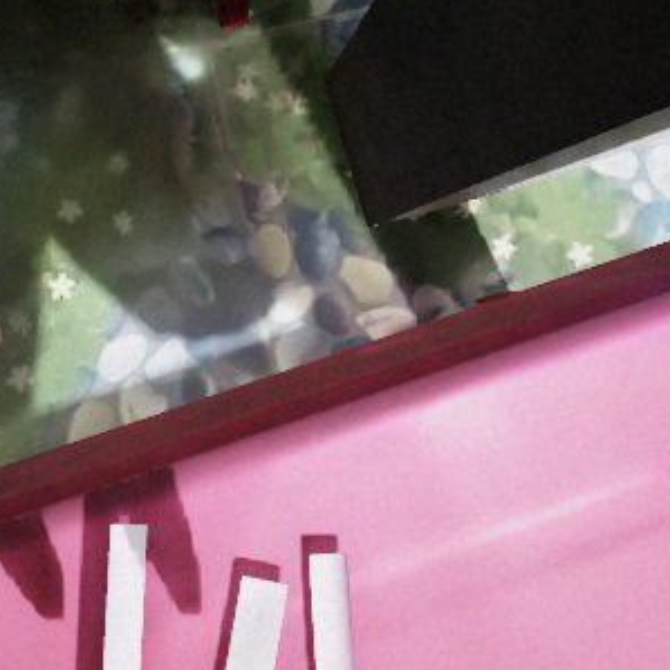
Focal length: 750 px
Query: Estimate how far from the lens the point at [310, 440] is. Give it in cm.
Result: 16.6 centimetres.
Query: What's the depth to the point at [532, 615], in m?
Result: 0.177 metres.
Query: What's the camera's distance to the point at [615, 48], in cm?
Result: 28.1 centimetres.
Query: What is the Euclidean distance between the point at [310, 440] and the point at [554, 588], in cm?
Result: 5.9 centimetres.
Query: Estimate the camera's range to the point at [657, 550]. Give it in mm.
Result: 182 millimetres.
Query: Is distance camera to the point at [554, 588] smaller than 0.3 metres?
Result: Yes.
